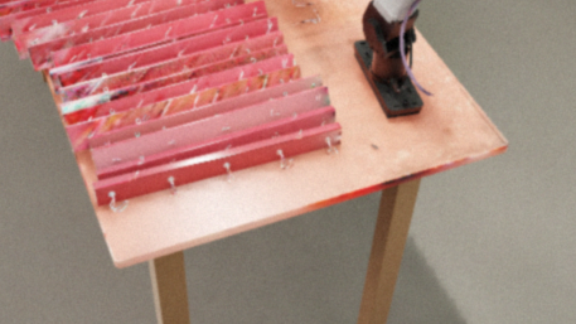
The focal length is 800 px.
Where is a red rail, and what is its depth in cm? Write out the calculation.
Pixel: (282, 145)
Opposite edges: (95, 199), (341, 136)
Size in pixels = √((341 − 95)² + (199 − 136)²) = 254 px
Actual size ≈ 40.7 cm
Distance = focal length × actual size / size in pixels = 800 × 40.7 / 254 = 128.2 cm
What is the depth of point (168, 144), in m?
1.280
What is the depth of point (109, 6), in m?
1.467
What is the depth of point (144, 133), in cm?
128.6
